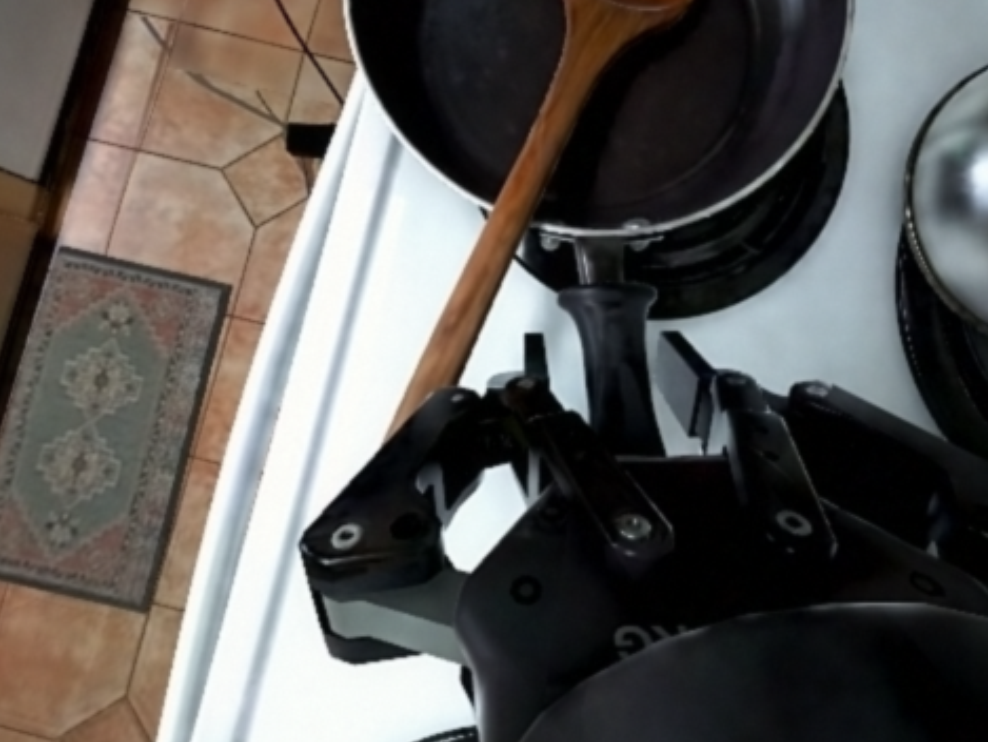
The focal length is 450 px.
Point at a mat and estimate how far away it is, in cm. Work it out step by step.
Pixel: (87, 536)
Edge pixels: (55, 594), (140, 263)
Apparent size = sqrt((140 - 55)^2 + (594 - 263)^2) = 342 px
Physical size ≈ 81.7 cm
Distance = focal length * physical size / apparent size = 450 * 81.7 / 342 = 107.5 cm
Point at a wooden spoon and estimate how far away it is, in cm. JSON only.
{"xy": [609, 11], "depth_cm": 19.0}
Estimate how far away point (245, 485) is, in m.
0.29
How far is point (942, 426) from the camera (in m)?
0.21
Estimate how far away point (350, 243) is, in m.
0.22
